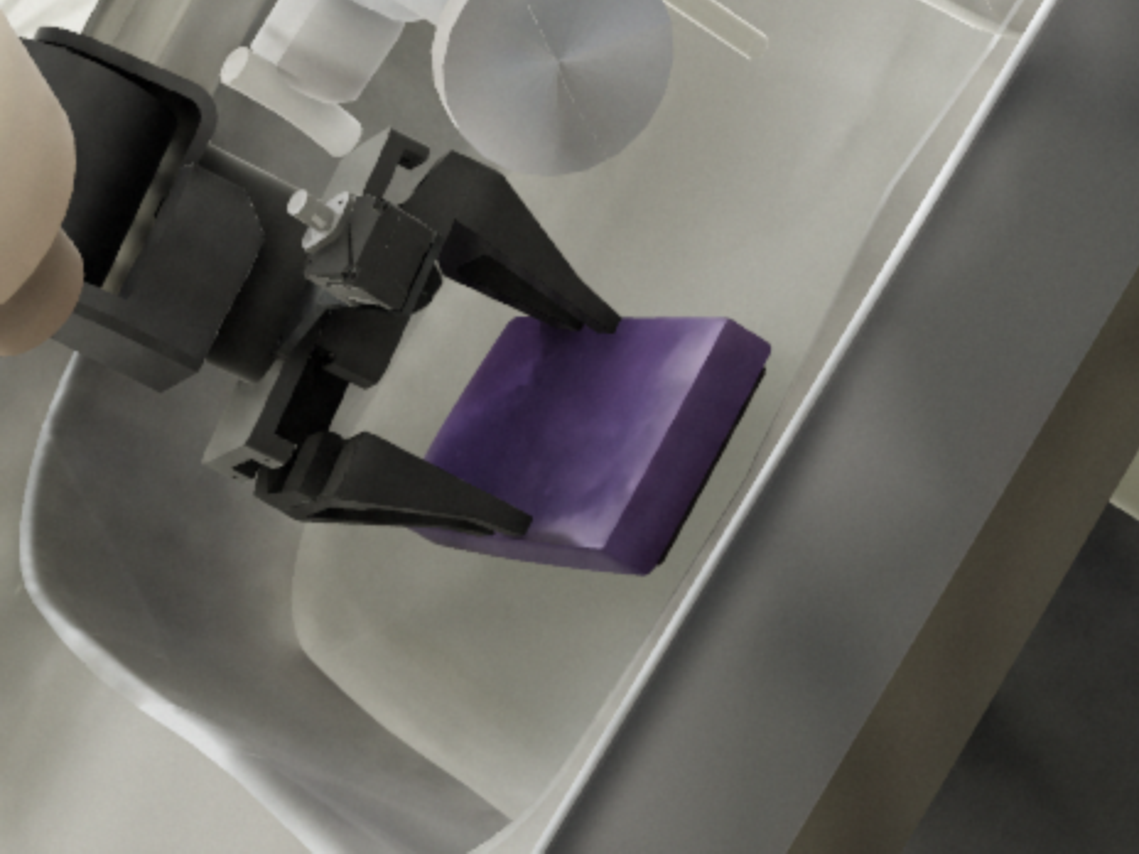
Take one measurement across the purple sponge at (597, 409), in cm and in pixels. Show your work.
Real span ≈ 8.0 cm
Edges: (517, 559), (647, 316)
Span in pixels = sqrt((647 - 517)^2 + (559 - 316)^2) = 276 px
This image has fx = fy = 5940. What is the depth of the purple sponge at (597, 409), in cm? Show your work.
Depth = focal length * real span / span in pixels = 5940 * 8.0 / 276 = 172.2 cm
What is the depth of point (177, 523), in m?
1.818
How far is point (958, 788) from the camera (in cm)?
248.5
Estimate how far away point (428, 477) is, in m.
1.690
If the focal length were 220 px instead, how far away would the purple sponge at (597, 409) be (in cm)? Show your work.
Depth = focal length * real span / span in pixels = 220 * 8.0 / 276 = 6.4 cm
